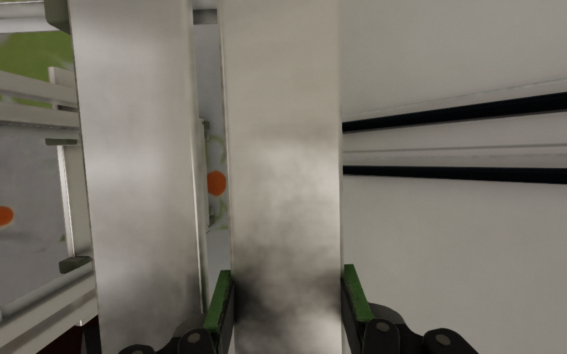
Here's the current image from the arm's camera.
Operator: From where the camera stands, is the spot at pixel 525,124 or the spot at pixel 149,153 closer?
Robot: The spot at pixel 149,153.
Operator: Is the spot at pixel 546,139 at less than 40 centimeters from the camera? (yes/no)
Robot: Yes.
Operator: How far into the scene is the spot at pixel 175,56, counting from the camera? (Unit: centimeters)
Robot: 13.0 centimeters.
